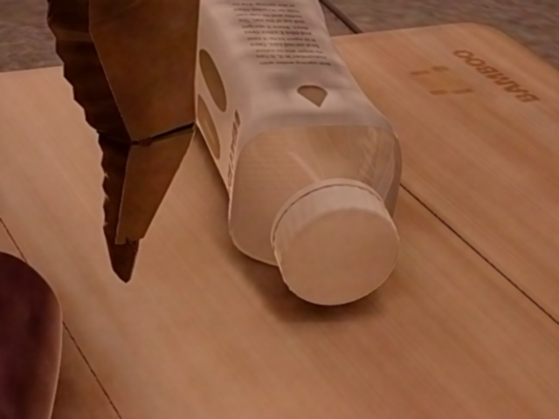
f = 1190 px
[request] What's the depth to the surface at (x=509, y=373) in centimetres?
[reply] About 38.4 cm.
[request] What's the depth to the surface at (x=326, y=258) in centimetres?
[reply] About 37.9 cm.
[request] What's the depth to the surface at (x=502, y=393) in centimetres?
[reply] About 37.5 cm.
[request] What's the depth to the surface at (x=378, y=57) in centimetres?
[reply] About 59.1 cm.
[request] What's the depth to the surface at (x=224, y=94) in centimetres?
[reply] About 44.1 cm.
